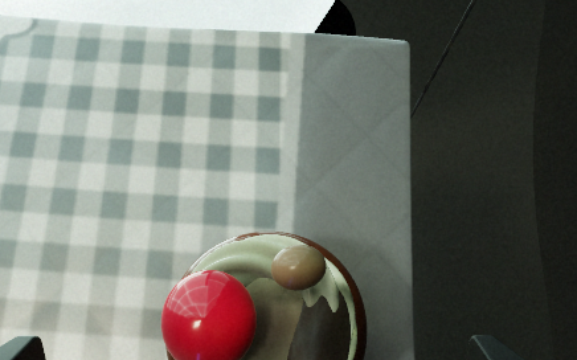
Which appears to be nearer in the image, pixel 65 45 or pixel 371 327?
pixel 371 327

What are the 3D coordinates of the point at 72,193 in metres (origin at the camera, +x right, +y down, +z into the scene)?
(-0.081, 0.005, 0.199)

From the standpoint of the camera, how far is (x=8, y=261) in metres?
0.191

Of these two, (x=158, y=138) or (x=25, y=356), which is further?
(x=158, y=138)

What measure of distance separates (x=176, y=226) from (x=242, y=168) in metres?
0.033

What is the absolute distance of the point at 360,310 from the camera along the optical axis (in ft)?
0.463

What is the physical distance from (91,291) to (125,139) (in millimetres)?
58

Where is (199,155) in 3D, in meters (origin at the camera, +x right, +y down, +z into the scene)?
(-0.034, -0.009, 0.204)

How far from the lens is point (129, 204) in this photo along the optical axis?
0.649ft

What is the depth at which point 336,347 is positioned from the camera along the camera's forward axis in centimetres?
12.6

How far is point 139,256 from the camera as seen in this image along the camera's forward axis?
0.630ft

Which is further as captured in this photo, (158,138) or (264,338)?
(158,138)

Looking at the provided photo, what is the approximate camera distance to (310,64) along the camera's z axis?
0.216 metres

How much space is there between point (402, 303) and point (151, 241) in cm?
9.4

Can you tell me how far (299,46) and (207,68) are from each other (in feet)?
0.127

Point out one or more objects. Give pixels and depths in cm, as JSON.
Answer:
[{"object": "chocolate cake", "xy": [215, 326], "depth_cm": 11.4}]

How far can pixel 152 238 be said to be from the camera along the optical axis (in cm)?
19.4

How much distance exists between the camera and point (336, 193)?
0.657 ft
